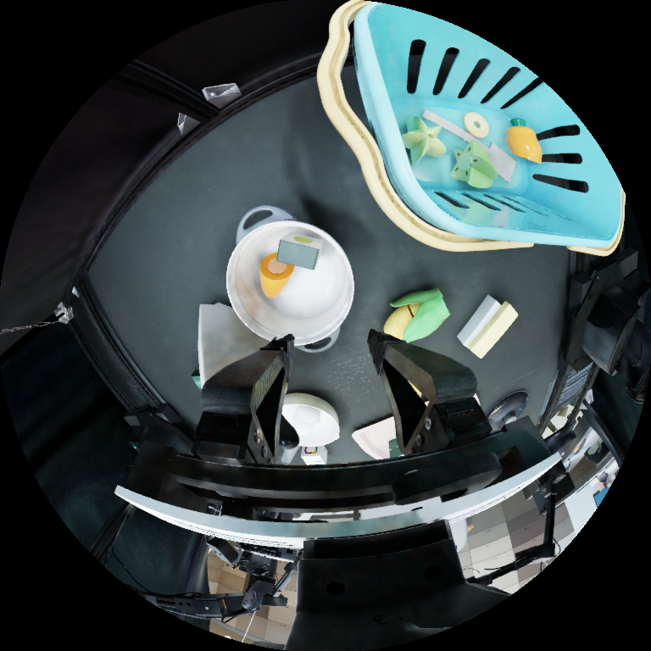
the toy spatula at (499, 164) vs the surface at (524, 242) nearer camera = surface at (524, 242)
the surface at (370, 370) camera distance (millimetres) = 300
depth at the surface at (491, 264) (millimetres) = 215
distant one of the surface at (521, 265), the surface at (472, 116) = surface at (521, 265)
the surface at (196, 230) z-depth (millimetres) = 224
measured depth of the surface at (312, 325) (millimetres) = 236
